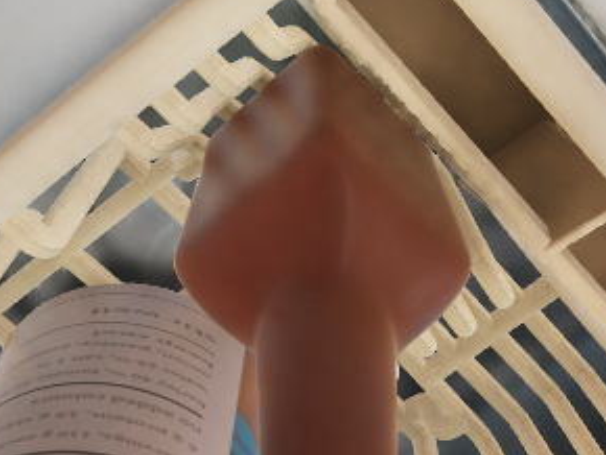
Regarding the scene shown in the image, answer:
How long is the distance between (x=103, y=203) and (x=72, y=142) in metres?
0.068

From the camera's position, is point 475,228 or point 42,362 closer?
point 475,228

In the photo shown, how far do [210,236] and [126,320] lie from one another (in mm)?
65

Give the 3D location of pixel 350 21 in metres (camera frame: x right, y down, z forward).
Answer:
(0.007, -0.028, 0.163)

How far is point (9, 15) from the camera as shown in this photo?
0.172 m

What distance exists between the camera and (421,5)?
0.669 feet

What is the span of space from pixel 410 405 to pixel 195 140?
0.084 meters

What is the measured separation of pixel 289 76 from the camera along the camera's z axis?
0.648 feet

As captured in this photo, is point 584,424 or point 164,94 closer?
point 164,94

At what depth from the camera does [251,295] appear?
0.530 feet

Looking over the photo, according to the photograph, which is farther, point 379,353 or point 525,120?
point 525,120

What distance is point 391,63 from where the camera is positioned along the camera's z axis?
166 millimetres

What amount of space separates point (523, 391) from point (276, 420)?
0.439 feet

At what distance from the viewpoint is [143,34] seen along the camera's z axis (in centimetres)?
16.7

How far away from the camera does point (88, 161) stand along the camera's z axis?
0.706 ft

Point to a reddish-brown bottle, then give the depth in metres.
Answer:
(281, 201), 0.164 metres

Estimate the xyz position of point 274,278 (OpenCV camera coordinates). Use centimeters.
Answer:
(-0.4, 0.7, 16.0)

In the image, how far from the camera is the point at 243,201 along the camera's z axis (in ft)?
0.556
